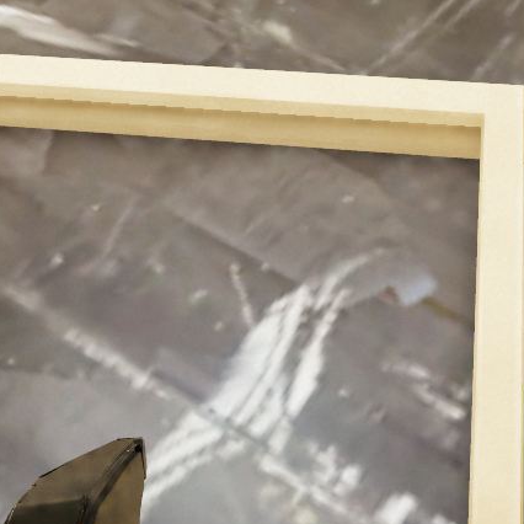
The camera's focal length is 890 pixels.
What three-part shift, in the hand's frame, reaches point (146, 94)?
1.6 inches to the left, 0.2 inches up and 6.4 inches forward in the gripper frame.
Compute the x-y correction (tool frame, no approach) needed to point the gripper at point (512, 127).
Go 2.3 inches to the right and 0.1 inches up.
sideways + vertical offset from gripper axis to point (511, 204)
The sideways and vertical offset from the gripper's axis to point (511, 204) is 2.1 inches to the right and 0.5 inches down.
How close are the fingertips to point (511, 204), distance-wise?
5.3 inches.
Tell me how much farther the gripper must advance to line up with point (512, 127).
5.6 inches ahead.
